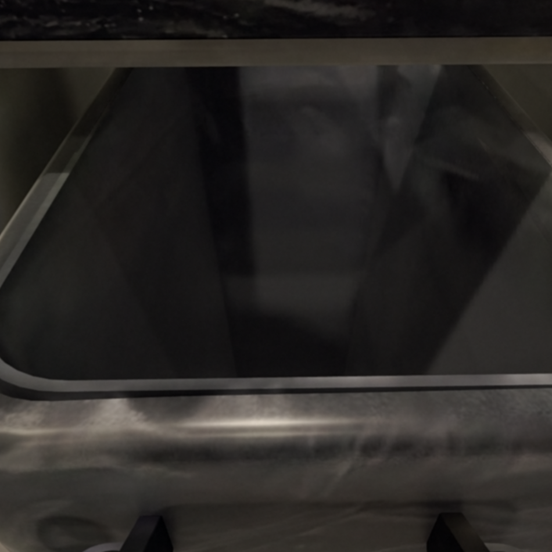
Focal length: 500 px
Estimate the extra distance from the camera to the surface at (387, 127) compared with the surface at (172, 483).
446mm.
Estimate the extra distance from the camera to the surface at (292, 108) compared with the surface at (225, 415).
460mm.
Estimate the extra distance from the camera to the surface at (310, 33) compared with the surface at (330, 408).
46mm.
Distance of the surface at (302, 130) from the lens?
620mm.
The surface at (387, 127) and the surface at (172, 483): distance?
528mm.
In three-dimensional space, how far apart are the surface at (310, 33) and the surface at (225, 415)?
143mm.
